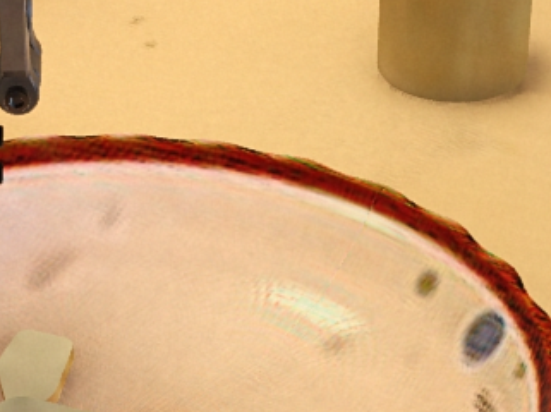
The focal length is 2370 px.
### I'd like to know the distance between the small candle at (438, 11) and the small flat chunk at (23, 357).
Approx. 22.1 cm.

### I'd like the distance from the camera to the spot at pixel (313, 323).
Approx. 62.7 cm.

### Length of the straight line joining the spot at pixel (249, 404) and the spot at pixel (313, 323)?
Approx. 3.5 cm.

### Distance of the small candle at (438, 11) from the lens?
Approx. 76.4 cm.

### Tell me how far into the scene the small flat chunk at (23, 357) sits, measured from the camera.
Approx. 60.6 cm.

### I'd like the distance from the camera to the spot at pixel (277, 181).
Approx. 65.0 cm.

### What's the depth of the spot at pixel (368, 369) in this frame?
Approx. 60.9 cm.

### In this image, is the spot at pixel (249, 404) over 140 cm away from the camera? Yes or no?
No.

